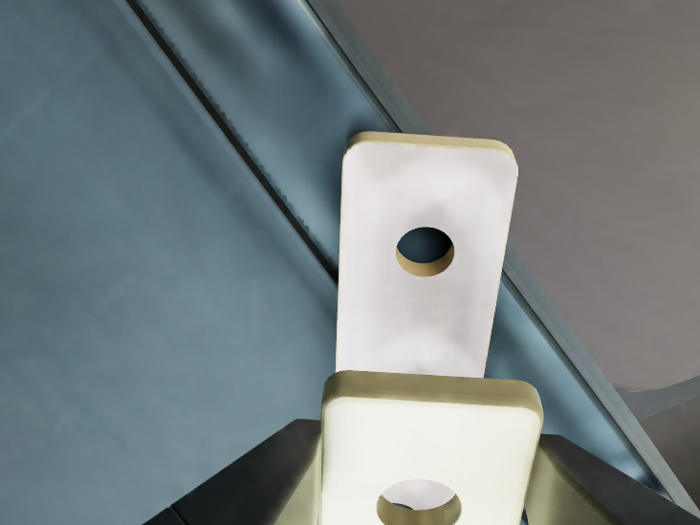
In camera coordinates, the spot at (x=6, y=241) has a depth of 14.3 cm.
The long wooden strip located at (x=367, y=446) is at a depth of 10.1 cm.
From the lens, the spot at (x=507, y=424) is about 9.7 cm away.
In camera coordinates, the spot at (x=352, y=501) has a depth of 10.7 cm.
